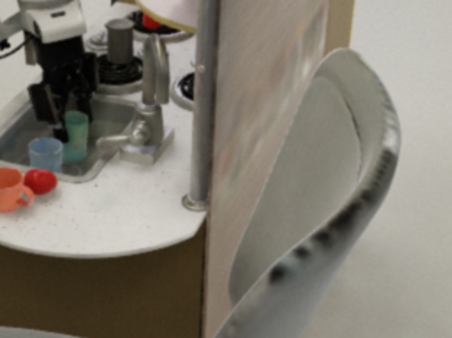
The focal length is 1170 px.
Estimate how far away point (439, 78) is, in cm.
318.0
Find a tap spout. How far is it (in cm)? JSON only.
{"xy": [159, 78], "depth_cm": 154.1}
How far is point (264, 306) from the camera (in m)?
0.878
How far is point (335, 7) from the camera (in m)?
2.116
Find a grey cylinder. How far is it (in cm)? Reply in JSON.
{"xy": [122, 46], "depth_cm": 186.8}
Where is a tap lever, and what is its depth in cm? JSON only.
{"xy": [109, 142], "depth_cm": 164.5}
